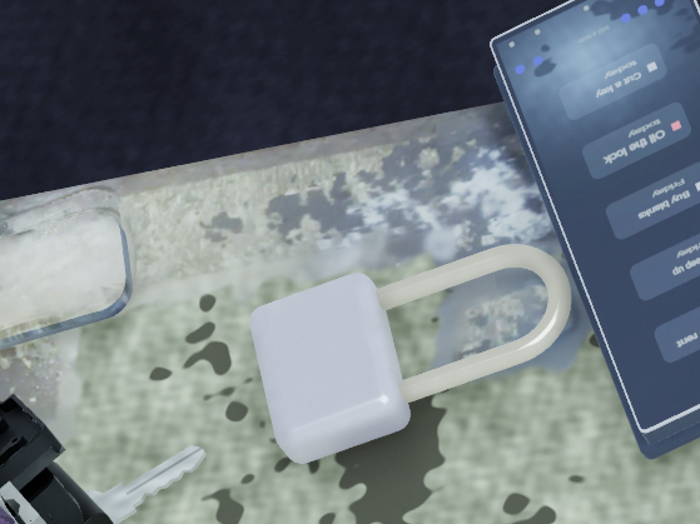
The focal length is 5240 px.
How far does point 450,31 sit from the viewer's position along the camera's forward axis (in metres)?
2.37

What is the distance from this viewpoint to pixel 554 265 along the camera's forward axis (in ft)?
5.91

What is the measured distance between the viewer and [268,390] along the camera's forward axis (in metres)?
1.81

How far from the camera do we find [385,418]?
1.79 m

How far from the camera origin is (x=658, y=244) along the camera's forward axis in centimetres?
178.4

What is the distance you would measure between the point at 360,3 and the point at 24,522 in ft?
2.27

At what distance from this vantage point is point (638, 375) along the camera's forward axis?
1763 millimetres

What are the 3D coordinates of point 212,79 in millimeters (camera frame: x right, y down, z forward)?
(-63, -84, 2398)

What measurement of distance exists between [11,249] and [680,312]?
10.33 inches

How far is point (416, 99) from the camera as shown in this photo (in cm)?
235.7

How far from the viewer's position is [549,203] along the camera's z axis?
5.942 feet

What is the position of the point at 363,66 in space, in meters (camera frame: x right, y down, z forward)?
(0.006, -0.088, 2.374)

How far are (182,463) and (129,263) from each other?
0.09 metres
